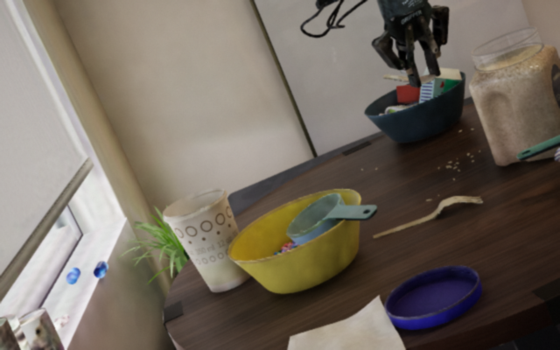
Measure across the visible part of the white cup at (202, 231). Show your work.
Real span: about 13.8 cm
Edge pixels: (191, 194), (221, 291)
Apparent span = sqrt((221 - 191)^2 + (291 - 194)^2) = 102 px
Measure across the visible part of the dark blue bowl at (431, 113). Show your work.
Real span: about 14.7 cm
Edge pixels: (374, 123), (463, 99)
Apparent span = sqrt((463 - 374)^2 + (123 - 99)^2) = 92 px
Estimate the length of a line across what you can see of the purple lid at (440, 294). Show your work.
Real span: about 9.5 cm
Edge pixels: (388, 315), (480, 279)
Apparent span = sqrt((480 - 388)^2 + (315 - 279)^2) = 99 px
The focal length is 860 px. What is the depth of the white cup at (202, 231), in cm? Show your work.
Depth = focal length * real span / apparent span = 860 * 13.8 / 102 = 116.4 cm
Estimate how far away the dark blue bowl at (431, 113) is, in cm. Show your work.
Depth = focal length * real span / apparent span = 860 * 14.7 / 92 = 137.4 cm
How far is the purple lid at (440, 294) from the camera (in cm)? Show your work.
Depth = focal length * real span / apparent span = 860 * 9.5 / 99 = 82.5 cm
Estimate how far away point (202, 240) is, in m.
1.087
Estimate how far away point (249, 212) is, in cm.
140.2
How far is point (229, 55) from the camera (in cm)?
277.1
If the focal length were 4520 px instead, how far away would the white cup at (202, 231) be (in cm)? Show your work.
Depth = focal length * real span / apparent span = 4520 * 13.8 / 102 = 611.5 cm
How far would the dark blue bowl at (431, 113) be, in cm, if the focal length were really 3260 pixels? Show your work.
Depth = focal length * real span / apparent span = 3260 * 14.7 / 92 = 520.9 cm
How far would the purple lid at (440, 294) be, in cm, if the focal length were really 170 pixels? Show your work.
Depth = focal length * real span / apparent span = 170 * 9.5 / 99 = 16.3 cm
